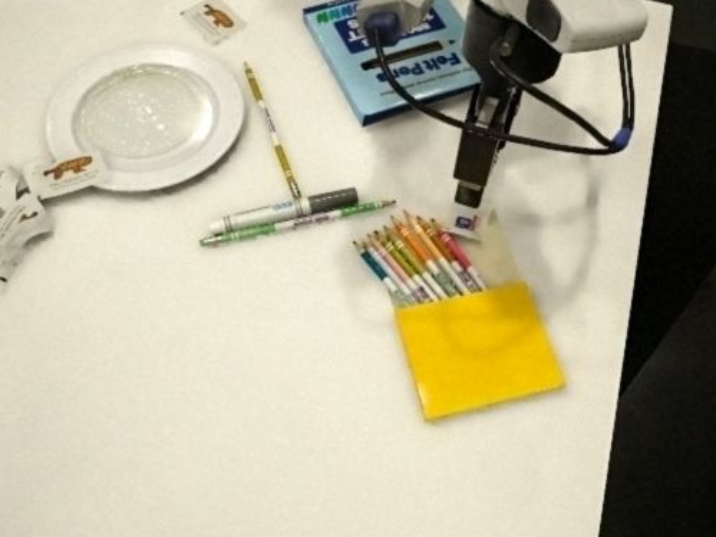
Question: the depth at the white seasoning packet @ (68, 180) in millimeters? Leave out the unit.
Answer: 666

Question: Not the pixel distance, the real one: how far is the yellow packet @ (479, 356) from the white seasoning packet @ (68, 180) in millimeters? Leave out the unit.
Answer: 403

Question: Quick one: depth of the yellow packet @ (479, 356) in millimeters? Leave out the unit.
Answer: 585

